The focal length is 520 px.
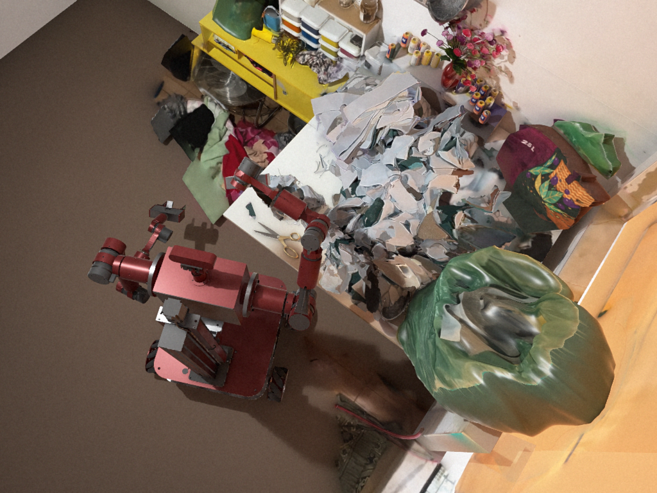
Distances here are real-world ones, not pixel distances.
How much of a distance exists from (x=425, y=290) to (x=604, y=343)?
628 millimetres

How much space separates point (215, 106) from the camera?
3.302m

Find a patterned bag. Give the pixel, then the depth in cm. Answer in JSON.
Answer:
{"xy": [541, 204], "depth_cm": 222.4}

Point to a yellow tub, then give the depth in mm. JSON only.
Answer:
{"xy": [330, 31], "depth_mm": 2536}

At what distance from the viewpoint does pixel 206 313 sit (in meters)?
2.046

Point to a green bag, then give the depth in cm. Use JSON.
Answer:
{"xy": [224, 11], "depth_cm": 269.4}

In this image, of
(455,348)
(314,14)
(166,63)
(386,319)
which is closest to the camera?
(455,348)

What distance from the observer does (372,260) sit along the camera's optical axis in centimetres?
199.4

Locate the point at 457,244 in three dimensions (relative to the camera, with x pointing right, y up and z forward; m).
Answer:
(0.506, 0.006, 2.020)

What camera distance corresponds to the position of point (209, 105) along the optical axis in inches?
129.73

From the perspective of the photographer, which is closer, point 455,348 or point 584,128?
point 455,348

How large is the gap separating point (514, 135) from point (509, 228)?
1.295 feet

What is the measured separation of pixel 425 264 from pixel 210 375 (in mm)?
1083

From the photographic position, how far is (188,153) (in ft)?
10.282

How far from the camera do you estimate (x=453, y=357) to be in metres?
1.646

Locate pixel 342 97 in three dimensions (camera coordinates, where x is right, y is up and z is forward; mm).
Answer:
(58, 627, 2180)

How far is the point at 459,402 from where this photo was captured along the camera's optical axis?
172.0 centimetres

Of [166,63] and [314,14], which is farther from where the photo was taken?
[166,63]

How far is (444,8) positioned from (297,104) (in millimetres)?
984

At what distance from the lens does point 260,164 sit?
10.497 ft
